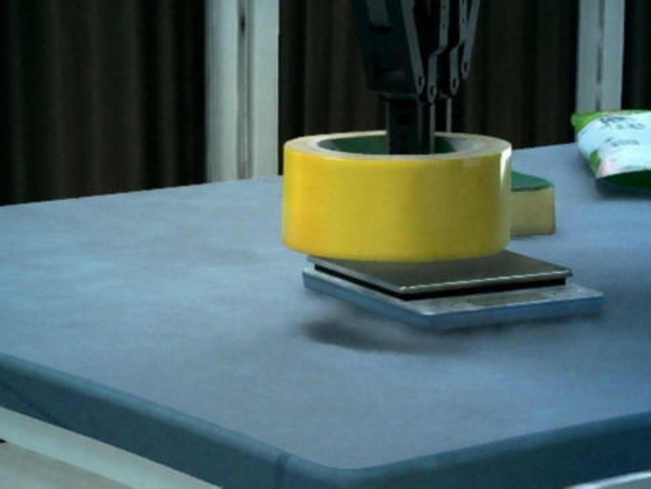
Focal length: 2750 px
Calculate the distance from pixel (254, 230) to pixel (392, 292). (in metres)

0.24 meters

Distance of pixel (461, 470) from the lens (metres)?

1.07 meters

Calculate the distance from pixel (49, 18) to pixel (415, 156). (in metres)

0.56 meters

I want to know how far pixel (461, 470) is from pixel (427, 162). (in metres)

0.19 meters

